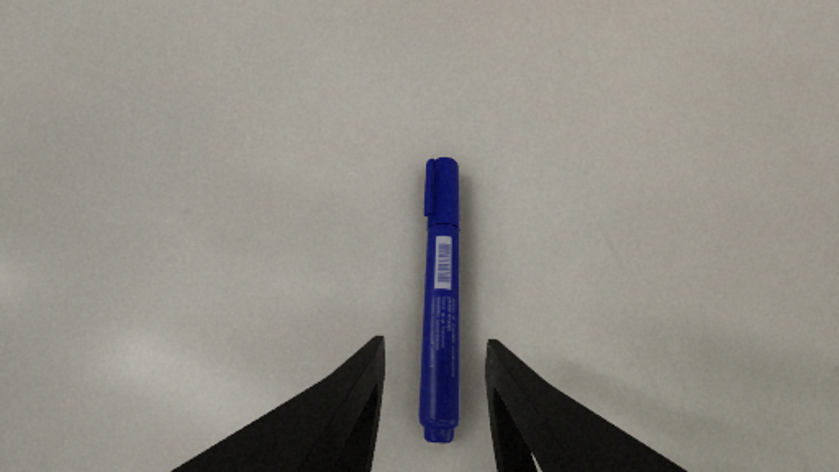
Looking through the camera, the blue marker near (443, 354) is about 13.9 centimeters away.
In reality, the blue marker near (443, 354) is 1.6 centimeters wide.
Taking its longest dimension, the blue marker near (443, 354) measures about 9.1 centimeters.
